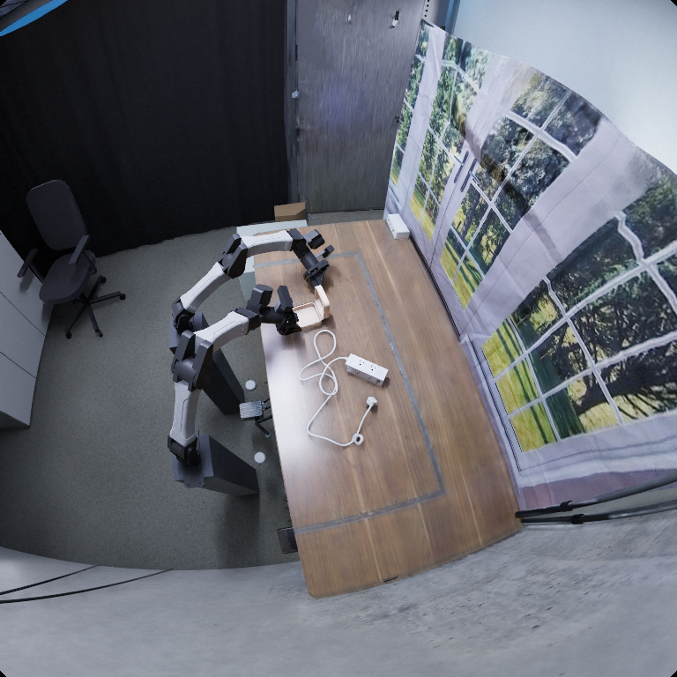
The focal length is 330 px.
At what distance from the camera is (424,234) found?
1315 mm

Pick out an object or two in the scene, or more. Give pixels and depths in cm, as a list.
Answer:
- white power strip cord (370, 399): 104.2 cm

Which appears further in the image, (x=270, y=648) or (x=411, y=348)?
(x=411, y=348)

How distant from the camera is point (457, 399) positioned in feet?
3.60

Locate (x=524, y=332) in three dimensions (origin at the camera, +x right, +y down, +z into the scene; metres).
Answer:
(0.527, -0.016, 0.826)

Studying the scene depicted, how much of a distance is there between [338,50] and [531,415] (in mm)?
2361

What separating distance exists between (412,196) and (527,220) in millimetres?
708

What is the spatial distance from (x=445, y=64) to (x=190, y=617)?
1929mm

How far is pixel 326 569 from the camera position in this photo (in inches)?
31.44

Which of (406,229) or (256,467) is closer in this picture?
(406,229)

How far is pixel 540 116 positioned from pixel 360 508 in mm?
1205

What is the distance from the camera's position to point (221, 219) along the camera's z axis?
102.50 inches

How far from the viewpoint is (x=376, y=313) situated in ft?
4.14

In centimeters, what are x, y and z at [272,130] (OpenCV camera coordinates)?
(-47.6, -151.2, 200.6)

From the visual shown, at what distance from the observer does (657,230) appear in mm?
386

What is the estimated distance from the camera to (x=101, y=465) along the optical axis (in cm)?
162.5

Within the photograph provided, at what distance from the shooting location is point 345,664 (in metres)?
0.34

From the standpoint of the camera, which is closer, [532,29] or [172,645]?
[172,645]
